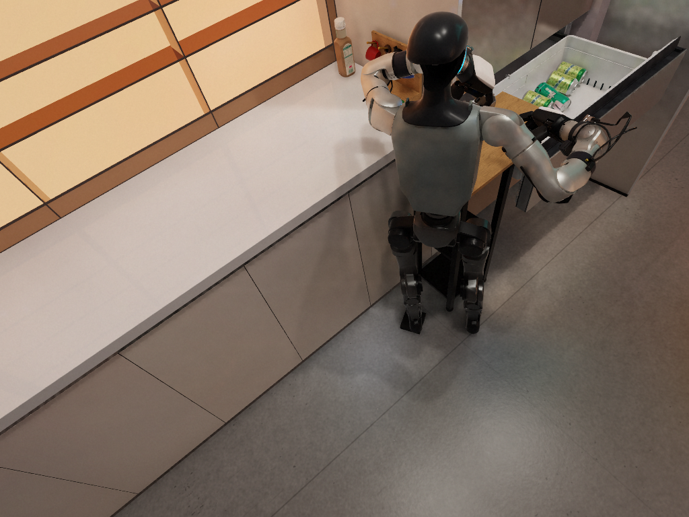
[request] What distance is there between the brown bottle at (x=348, y=64) and point (x=406, y=465)?
[reply] 1.54 meters
[request] Looking at this photo, what's the depth of the brown bottle at (x=348, y=64)?
[reply] 1.54 meters
[request] Depth of point (x=350, y=176) from the viewer?
[reply] 1.25 meters
[request] Depth of the light green can at (x=568, y=87) from the viewer?
[reply] 1.65 meters
[request] How far is the light green can at (x=568, y=87) away from point (x=19, y=516)?
[reply] 2.43 meters
[request] Looking at this photo, what's the depth of point (x=384, y=439)?
[reply] 1.58 meters
[request] Quick check: how far is point (x=350, y=176) from point (x=444, y=200)?
[reply] 0.33 meters
